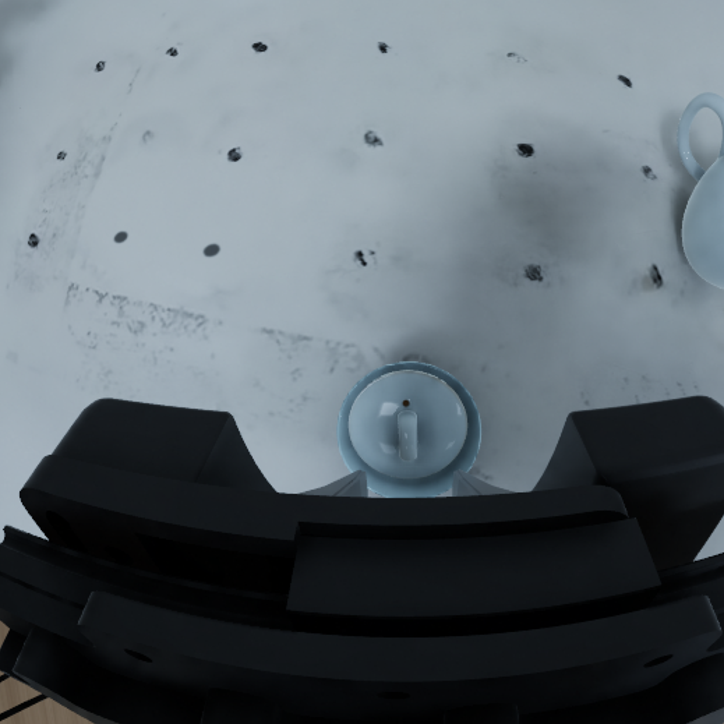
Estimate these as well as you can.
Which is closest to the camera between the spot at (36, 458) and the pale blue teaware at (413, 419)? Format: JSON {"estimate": "pale blue teaware at (413, 419)"}
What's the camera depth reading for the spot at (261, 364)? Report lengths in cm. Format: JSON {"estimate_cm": 24.8}
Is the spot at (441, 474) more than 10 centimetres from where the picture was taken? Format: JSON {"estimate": true}
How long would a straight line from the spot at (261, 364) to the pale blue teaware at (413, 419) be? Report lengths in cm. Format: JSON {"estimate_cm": 9.9}
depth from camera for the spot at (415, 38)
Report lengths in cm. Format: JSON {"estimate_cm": 26.0}
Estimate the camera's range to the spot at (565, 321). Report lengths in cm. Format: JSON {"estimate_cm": 23.3}
